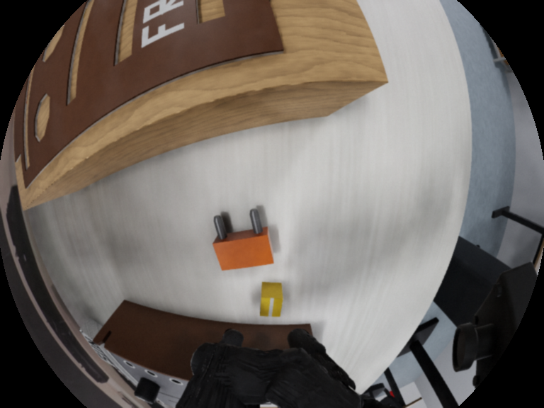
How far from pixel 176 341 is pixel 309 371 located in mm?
173

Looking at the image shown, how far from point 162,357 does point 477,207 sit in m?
2.079

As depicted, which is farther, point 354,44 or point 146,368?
point 146,368

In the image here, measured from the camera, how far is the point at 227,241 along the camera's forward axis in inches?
5.27

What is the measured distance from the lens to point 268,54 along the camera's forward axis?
0.047 metres

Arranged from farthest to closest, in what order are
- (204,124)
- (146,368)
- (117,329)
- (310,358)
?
(117,329), (146,368), (204,124), (310,358)

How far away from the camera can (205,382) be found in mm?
35

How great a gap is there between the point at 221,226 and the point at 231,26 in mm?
123

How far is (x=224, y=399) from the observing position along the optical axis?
0.102 ft

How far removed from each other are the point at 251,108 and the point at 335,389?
102 mm

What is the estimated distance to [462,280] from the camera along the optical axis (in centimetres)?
19.6

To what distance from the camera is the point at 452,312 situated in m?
0.199

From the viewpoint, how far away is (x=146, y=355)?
0.111 meters

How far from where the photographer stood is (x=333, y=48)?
47 millimetres

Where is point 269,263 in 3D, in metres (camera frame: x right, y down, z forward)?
(-0.002, 0.045, 0.139)

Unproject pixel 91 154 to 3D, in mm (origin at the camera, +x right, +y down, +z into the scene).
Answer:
(-78, -21, 53)

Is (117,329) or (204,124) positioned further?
(117,329)
